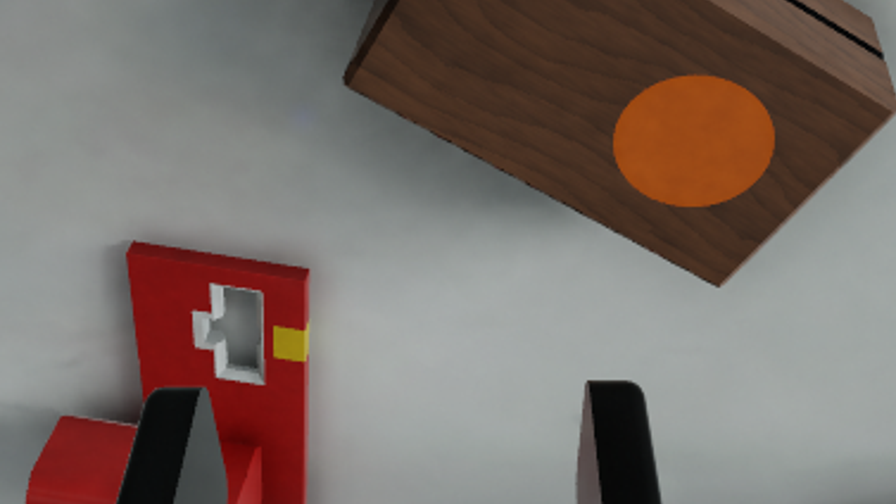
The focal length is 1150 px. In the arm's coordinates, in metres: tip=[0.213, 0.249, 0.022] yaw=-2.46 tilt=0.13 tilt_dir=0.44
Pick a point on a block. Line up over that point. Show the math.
Block: pixel (695, 72)
Going straight down, the gripper lands at: (479, 71)
Gap right in the picture ≈ 0.037 m
Gap up in the picture ≈ 0.003 m
Picture right, in the arm's axes = (cos(yaw), sin(yaw)) = (cos(-2.46), sin(-2.46)) = (-0.777, -0.630)
Picture up, in the arm's axes = (-sin(yaw), cos(yaw)) = (0.630, -0.777)
Move = gap right · picture right + gap up · picture up = 0.037 · (-0.777, -0.630) + 0.003 · (0.630, -0.777) = (-0.027, -0.026) m
Goal = tip + move = (0.213, 0.249) + (-0.027, -0.026) = (0.186, 0.223) m
Distance to move = √((-0.027)² + (-0.026)²) = 0.037 m
Lined up to begin with (within 0.02 m)? 0.037 ≥ 0.02, so no
